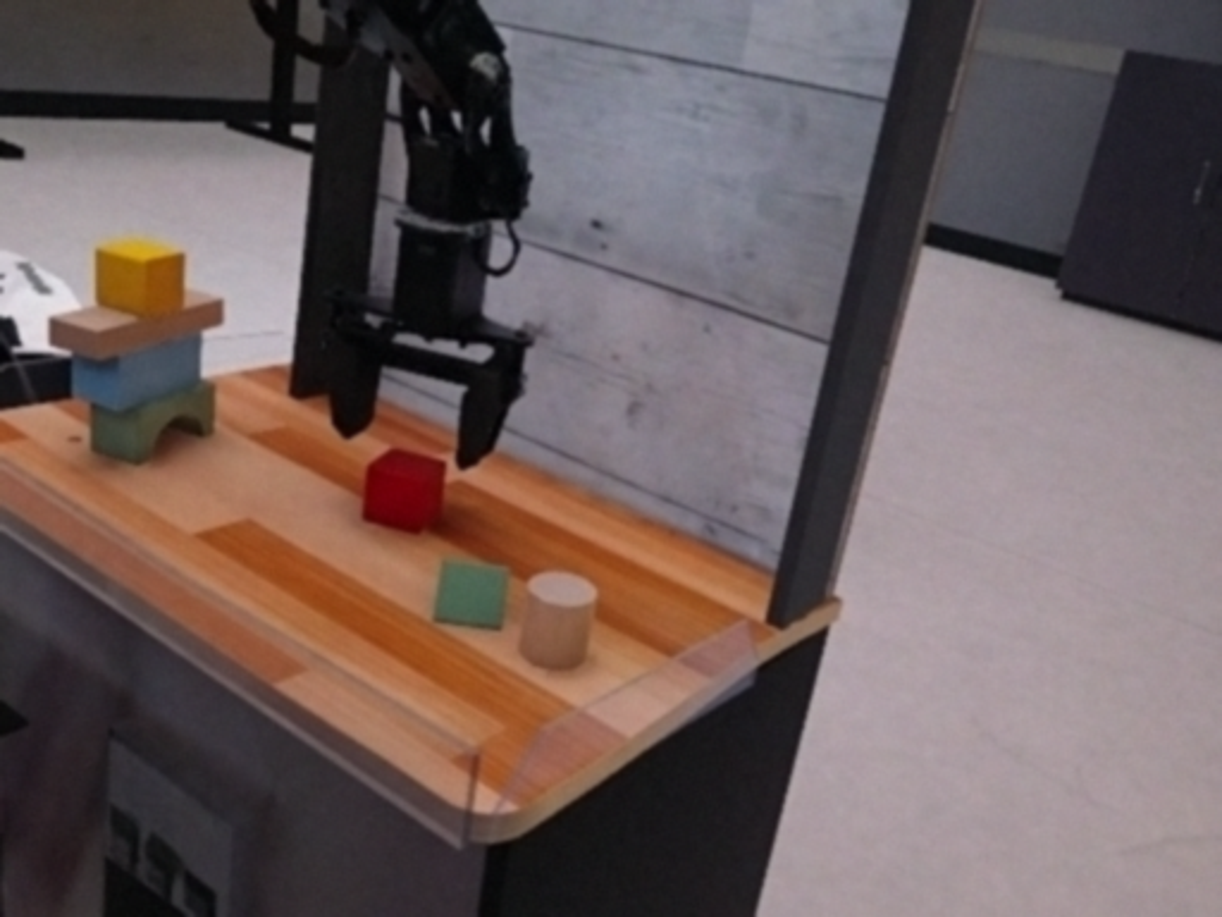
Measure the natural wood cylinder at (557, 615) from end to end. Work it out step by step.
Actual size ≈ 4.0 cm
Edges: (549, 671), (564, 573)
Size in the image = sqrt((564 - 549)^2 + (671 - 573)^2) = 99 px
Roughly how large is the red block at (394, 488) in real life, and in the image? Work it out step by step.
Actual size ≈ 3.9 cm
Edges: (365, 481), (441, 500)
Size in the image = sqrt((441 - 365)^2 + (500 - 481)^2) = 78 px
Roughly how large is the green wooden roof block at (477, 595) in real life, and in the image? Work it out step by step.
Actual size ≈ 2.9 cm
Edges: (436, 590), (505, 599)
Size in the image = sqrt((505 - 436)^2 + (599 - 590)^2) = 70 px
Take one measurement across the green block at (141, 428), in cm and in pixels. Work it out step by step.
Actual size ≈ 6.5 cm
Edges: (90, 440), (214, 413)
Size in the image = sqrt((214 - 90)^2 + (440 - 413)^2) = 127 px
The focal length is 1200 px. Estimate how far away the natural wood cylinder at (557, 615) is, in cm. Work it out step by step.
Distance = focal length * actual size / size in the image = 1200 * 4.0 / 99 = 48.5 cm
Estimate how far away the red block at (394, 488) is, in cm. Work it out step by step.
Distance = focal length * actual size / size in the image = 1200 * 3.9 / 78 = 60.0 cm
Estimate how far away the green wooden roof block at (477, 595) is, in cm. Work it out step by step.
Distance = focal length * actual size / size in the image = 1200 * 2.9 / 70 = 49.7 cm
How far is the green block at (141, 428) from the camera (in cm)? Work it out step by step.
Distance = focal length * actual size / size in the image = 1200 * 6.5 / 127 = 61.4 cm
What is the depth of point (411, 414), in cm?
72.0
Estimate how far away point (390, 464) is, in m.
0.567
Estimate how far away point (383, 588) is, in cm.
51.7
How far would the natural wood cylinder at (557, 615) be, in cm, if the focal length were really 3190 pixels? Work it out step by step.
Distance = focal length * actual size / size in the image = 3190 * 4.0 / 99 = 128.9 cm
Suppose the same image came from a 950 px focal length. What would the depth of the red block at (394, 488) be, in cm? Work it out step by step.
Distance = focal length * actual size / size in the image = 950 * 3.9 / 78 = 47.5 cm
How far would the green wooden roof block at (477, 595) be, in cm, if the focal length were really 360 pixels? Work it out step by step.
Distance = focal length * actual size / size in the image = 360 * 2.9 / 70 = 14.9 cm
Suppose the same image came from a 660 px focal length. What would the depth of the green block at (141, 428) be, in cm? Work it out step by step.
Distance = focal length * actual size / size in the image = 660 * 6.5 / 127 = 33.8 cm
